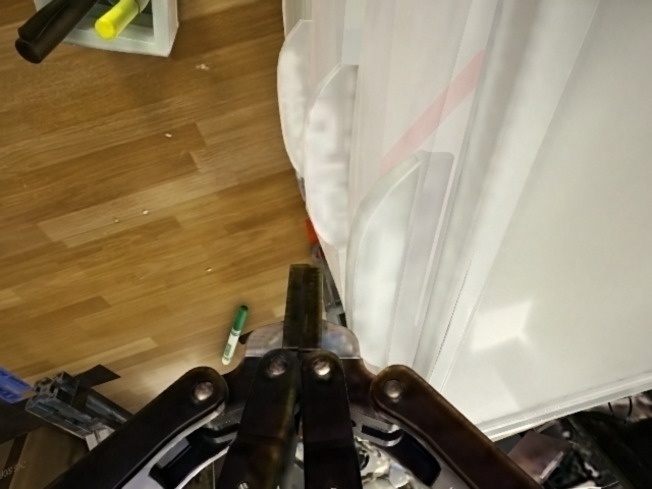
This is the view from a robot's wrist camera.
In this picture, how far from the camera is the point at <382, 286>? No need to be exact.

5 in.

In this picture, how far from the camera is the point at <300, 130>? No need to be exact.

10 in.

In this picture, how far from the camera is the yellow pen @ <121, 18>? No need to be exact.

7 in.

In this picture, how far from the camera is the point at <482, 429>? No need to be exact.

8 in.

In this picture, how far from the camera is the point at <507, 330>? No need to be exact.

5 in.

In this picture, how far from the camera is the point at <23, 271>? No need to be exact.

16 in.

